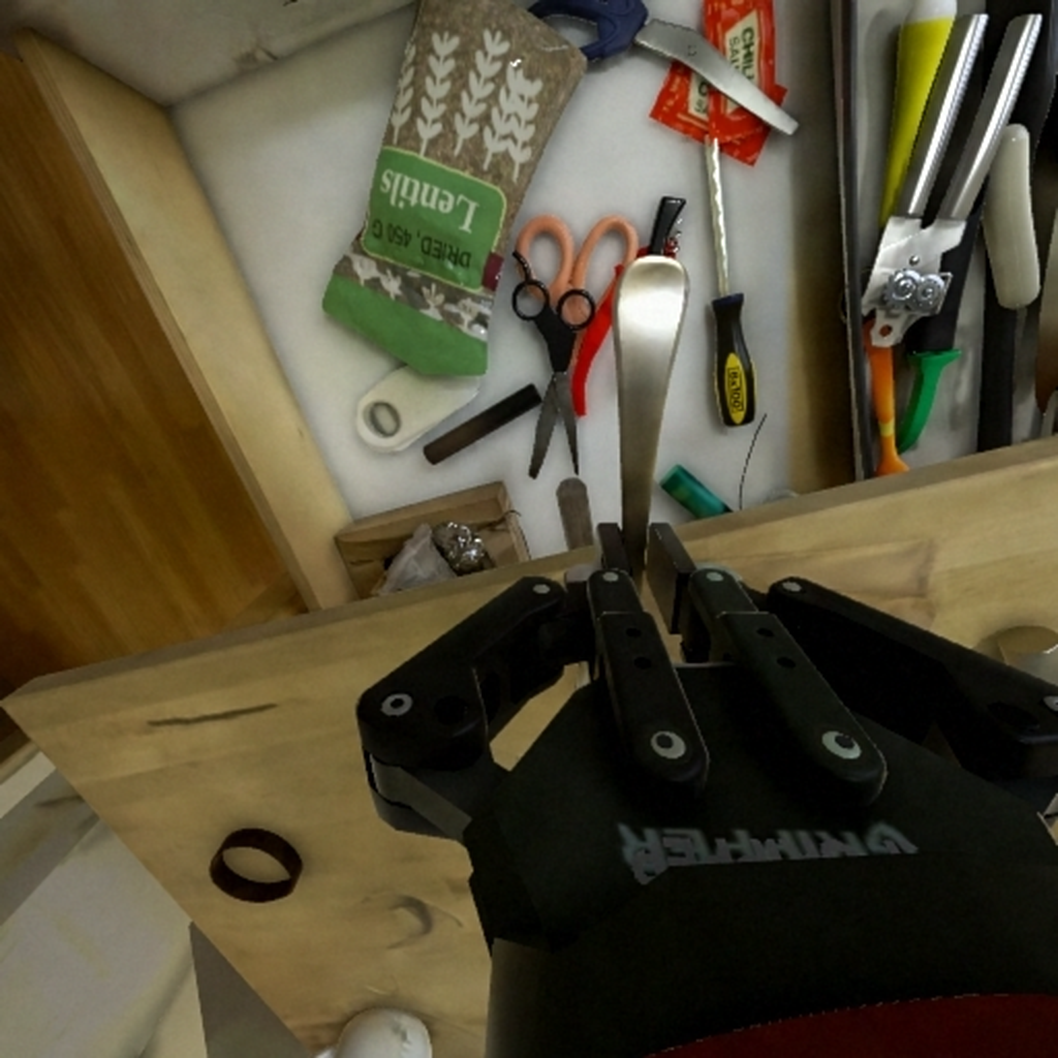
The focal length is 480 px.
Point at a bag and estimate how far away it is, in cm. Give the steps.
Location: (461, 112)
Edge pixels: (378, 158), (520, 204)
Apparent size = √((520 − 378)² + (204 − 158)²) = 149 px
Physical size ≈ 9.2 cm
Distance from the camera = focal length × physical size ÷ apparent size = 480 × 9.2 ÷ 149 = 29.6 cm
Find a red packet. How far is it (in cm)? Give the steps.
Location: (689, 104)
Edge pixels: (661, 88), (708, 112)
Apparent size = √((708 − 661)² + (112 − 88)²) = 53 px
Physical size ≈ 3.4 cm
Distance from the camera = focal length × physical size ÷ apparent size = 480 × 3.4 ÷ 53 = 30.8 cm
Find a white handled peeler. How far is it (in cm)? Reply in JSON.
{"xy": [1007, 232], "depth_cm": 31.4}
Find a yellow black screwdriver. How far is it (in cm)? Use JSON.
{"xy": [730, 352], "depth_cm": 35.0}
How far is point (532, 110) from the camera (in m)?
0.285
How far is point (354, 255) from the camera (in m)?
0.335
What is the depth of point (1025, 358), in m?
0.358
